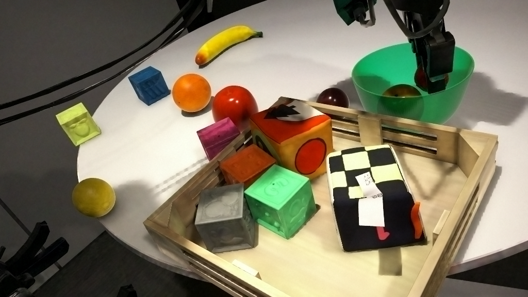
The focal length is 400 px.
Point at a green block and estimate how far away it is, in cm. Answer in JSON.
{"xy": [278, 212], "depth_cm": 42.9}
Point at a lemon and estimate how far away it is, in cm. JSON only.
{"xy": [93, 196], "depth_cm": 54.9}
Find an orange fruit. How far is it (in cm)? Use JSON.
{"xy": [197, 94], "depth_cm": 71.9}
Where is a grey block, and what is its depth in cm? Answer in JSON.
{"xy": [214, 223], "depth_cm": 43.5}
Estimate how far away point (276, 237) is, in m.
0.46
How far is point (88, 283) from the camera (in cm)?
148.3
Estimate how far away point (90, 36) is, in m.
1.47
